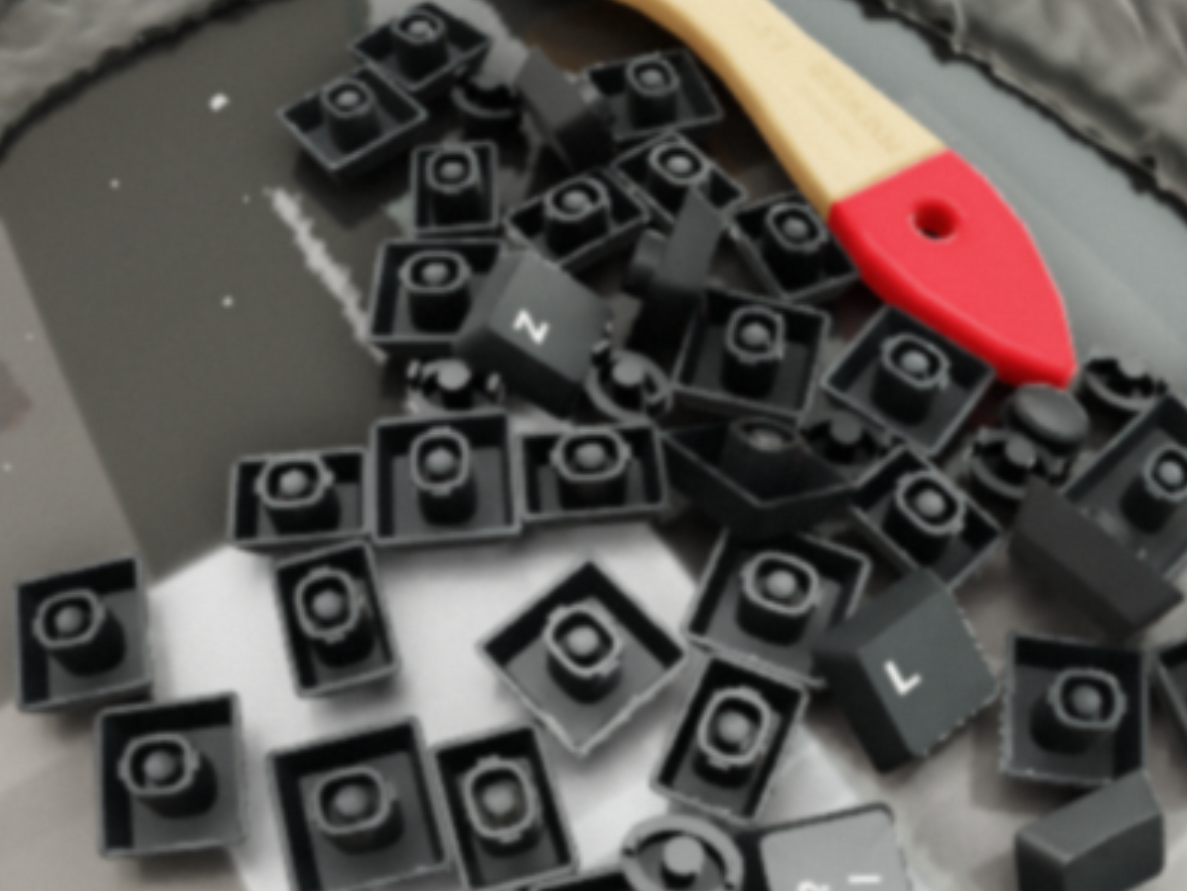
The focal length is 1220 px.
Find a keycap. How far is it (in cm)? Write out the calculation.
Pixel: (762, 487)
Opposite edges: (689, 426), (821, 524)
Span in pixels = sqrt((821 - 689)^2 + (524 - 426)^2) = 164 px
Physical span: about 1.9 cm
Distance from the camera = focal length * physical span / span in pixels = 1220 * 1.9 / 164 = 14.1 cm
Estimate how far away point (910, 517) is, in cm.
13.8
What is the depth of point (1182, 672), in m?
0.137
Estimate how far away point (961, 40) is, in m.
0.194
